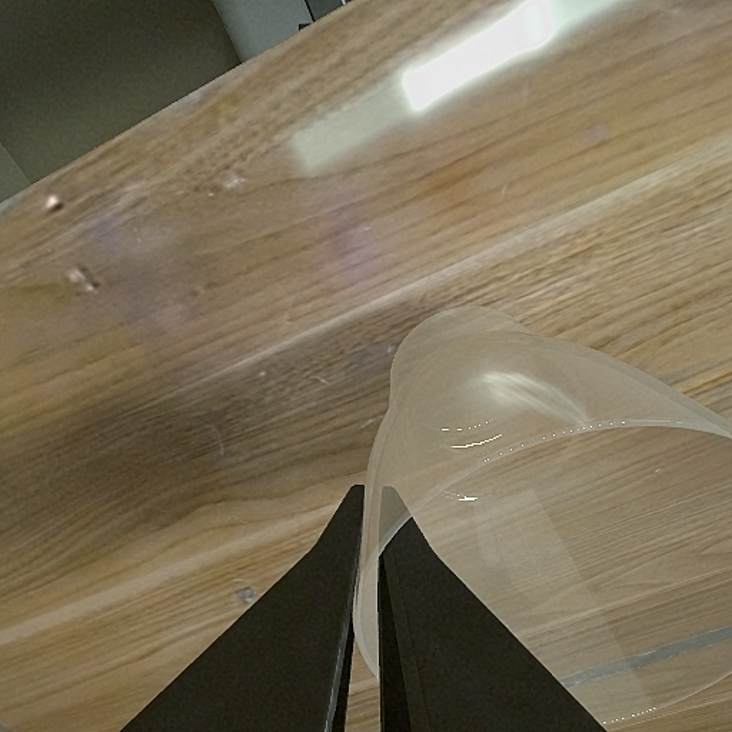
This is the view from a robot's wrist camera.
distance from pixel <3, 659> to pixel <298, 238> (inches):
14.9
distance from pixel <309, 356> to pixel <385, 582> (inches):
5.6
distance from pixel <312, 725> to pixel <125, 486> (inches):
10.1
